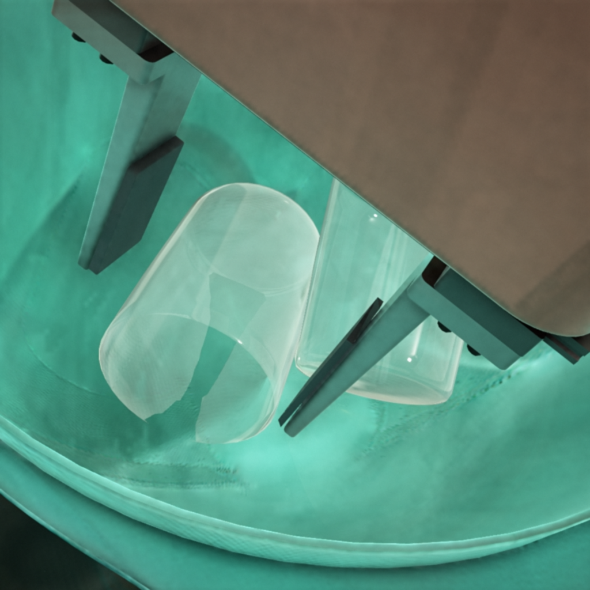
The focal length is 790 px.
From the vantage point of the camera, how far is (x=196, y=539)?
13.7 cm

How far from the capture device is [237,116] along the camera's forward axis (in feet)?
0.983

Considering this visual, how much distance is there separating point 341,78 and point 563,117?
0.040m

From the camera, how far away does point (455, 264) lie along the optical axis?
155mm

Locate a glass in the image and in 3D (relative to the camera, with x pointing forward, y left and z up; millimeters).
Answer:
(213,258), at (232, 24, 11)

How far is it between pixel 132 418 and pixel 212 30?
13.5 centimetres

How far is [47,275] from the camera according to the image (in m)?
0.254

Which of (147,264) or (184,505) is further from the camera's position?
(147,264)

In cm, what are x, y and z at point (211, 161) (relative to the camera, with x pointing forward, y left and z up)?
(30.1, 3.2, 5.1)

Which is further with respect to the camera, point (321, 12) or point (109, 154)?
point (109, 154)

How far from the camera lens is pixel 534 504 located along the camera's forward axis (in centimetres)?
19.4

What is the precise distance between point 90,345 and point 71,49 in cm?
9.6

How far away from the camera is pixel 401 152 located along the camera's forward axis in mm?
147

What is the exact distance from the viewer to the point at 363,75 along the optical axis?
14.2cm

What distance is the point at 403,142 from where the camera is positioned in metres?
0.145

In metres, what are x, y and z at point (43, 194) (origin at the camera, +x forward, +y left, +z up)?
(0.257, 0.081, 0.033)

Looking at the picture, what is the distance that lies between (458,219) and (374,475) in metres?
0.122

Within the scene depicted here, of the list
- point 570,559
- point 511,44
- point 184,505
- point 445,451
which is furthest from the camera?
point 445,451
